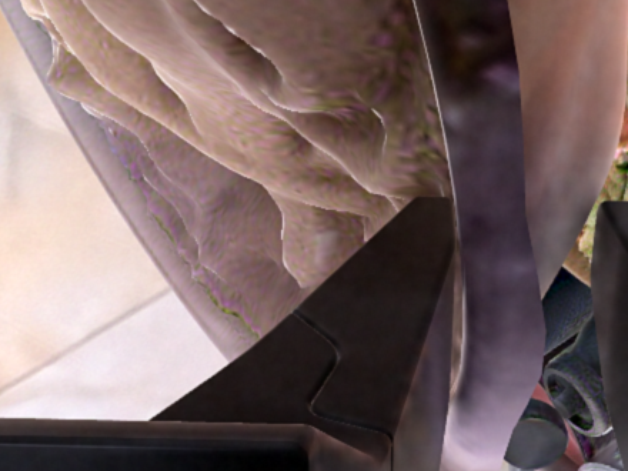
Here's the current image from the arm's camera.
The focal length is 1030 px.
In this photo, does the point at (254,374) lie less than 50 millimeters from the point the shot was taken from? Write 1 for yes and 0 for no. 0
So how far away from us is the point at (152,132) in this picture? Roughly 209 millimeters
Looking at this photo, is the point at (394,367) or the point at (595,251) farther from where the picture was taken? The point at (595,251)
which one is more distant the point at (478,328) or the point at (371,60) The point at (371,60)
Estimate how far from the lens the point at (471,130) is. Roughly 71 millimeters
Give me the direct distance from the point at (471,130) to the point at (595,251). Roughly 42 millimeters
